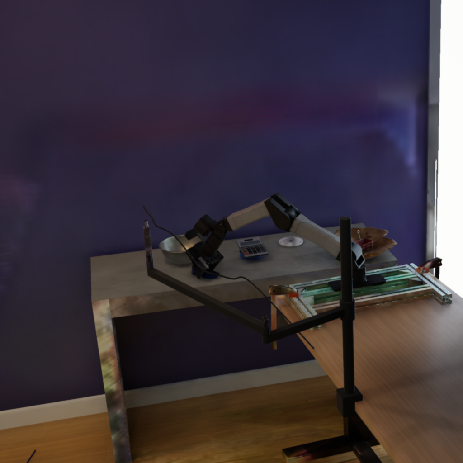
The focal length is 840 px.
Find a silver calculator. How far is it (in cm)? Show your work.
Position in the image: (252, 245)
Edges: (239, 249), (264, 245)
Size in pixels = √((264 − 239)² + (249 − 245)²) = 25 px
True size ≈ 10.3 cm
Depth = focal length × true size / size in pixels = 840 × 10.3 / 25 = 346.1 cm
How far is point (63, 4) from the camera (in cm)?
320.2
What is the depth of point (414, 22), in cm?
349.8
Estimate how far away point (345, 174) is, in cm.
366.8
